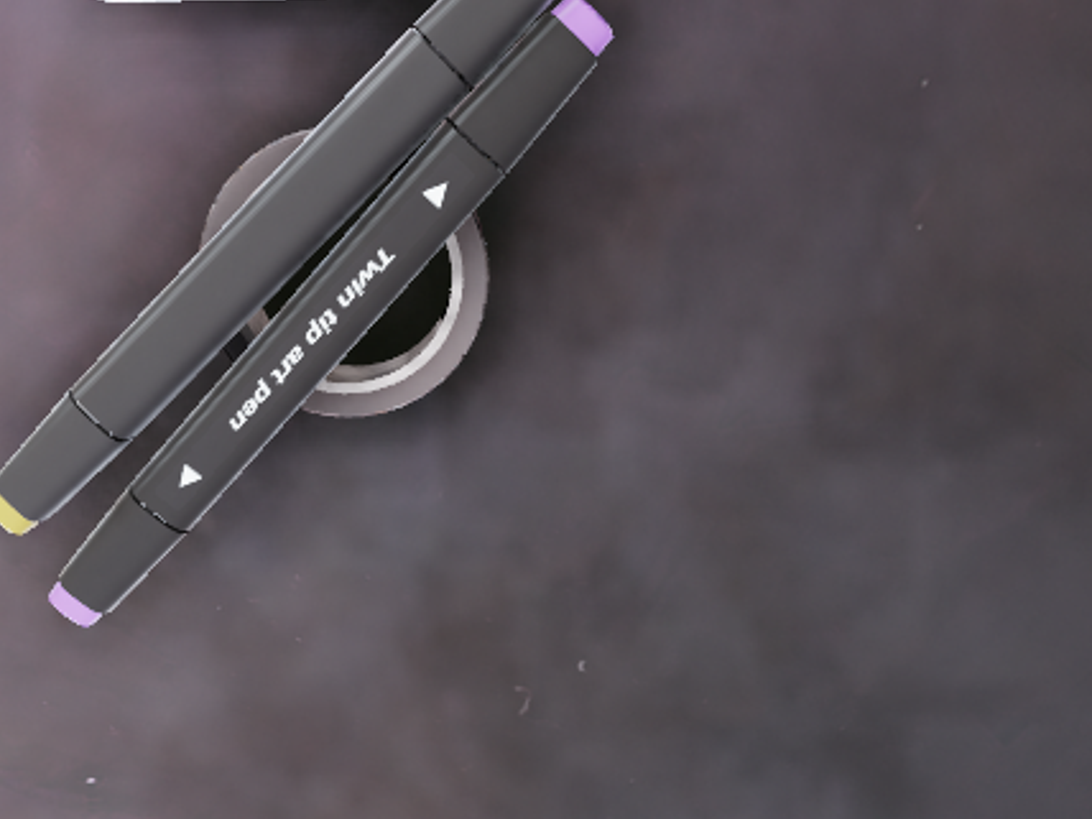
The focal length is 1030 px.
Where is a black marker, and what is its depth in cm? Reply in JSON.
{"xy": [230, 419], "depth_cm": 19.1}
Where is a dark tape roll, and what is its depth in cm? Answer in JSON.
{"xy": [401, 389], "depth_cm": 20.4}
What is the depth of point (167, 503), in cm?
19.5
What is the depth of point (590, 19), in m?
0.175
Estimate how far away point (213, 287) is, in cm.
18.5
